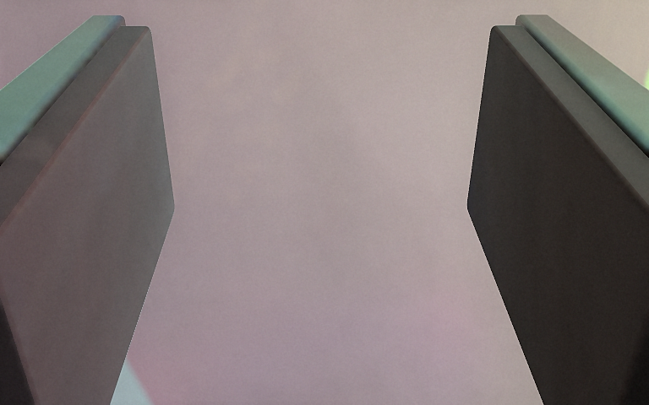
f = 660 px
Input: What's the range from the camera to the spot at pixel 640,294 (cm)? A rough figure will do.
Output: Around 4 cm
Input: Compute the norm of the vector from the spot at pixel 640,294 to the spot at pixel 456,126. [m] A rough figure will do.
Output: Around 0.11 m
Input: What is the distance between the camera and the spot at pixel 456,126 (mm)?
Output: Around 147 mm
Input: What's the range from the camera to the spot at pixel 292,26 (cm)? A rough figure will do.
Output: Around 14 cm
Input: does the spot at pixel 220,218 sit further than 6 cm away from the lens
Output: Yes
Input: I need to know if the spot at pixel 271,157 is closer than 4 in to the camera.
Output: No
